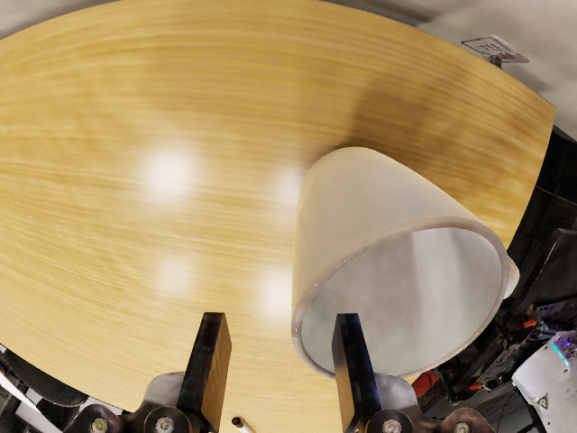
Operator: Farther one, the white mug at (343, 224) or the point at (517, 347)?
Robot: point at (517, 347)
Operator: Tell which is farther away: the point at (80, 101) or the point at (341, 339).
Robot: point at (80, 101)
Operator: What depth would a depth sensor at the camera report for the point at (306, 119) (centimetres)?
Robot: 17.1
Operator: Depth of the point at (175, 195) from the viewer (centimetres)?
Robot: 19.6
Operator: From the camera's point of view, is the point at (426, 231) more than 10 cm away? Answer yes or no.
Robot: Yes
